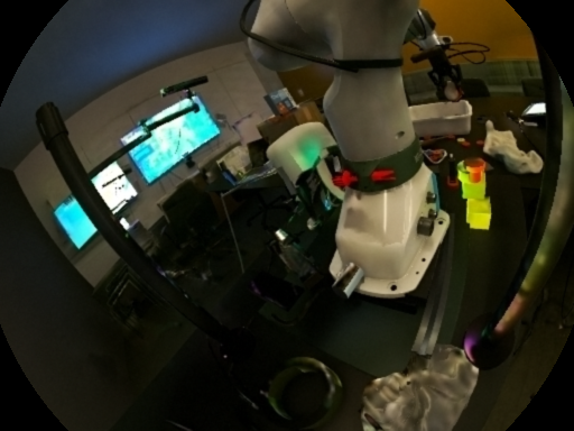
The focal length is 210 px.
**Question:** Now determine: pixel (172, 282) or the white towel seen at (503, 152), which is farther from the camera?
**Answer:** The white towel seen at (503, 152).

**Question:** Pixel (404, 165) is how far from the camera?
**Answer:** Approximately 0.218 metres.

**Question:** 0.2 metres — is the white rounded shell seen at (298, 147) closer than that to the camera? (yes/no)
**Answer:** No.

